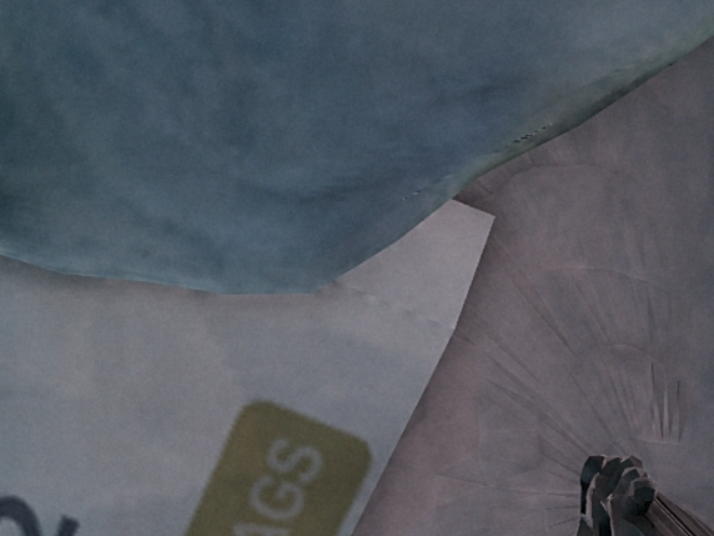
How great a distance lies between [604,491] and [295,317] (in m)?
0.030

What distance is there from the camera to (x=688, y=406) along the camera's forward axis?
0.132 metres

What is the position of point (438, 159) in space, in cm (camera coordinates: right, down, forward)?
(0.5, -0.7, 7.9)

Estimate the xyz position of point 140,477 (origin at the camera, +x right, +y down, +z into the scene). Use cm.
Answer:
(-2.0, 2.0, 11.8)

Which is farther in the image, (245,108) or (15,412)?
(15,412)

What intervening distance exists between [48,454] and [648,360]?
60mm

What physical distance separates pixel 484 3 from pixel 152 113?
0.072 feet

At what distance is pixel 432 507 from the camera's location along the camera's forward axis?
144 millimetres

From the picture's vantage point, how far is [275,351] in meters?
0.111

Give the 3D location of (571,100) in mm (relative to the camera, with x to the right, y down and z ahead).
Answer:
(13, -10, 77)

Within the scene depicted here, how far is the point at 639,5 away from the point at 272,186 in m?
0.025

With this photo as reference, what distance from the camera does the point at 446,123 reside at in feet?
0.254

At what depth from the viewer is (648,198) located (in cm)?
12.4

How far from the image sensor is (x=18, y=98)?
8.0cm

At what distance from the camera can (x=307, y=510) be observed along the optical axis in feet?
0.383

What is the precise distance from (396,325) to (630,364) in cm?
3.4

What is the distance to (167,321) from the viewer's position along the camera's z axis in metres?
0.112

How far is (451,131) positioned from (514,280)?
56 millimetres

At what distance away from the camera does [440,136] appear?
78 mm
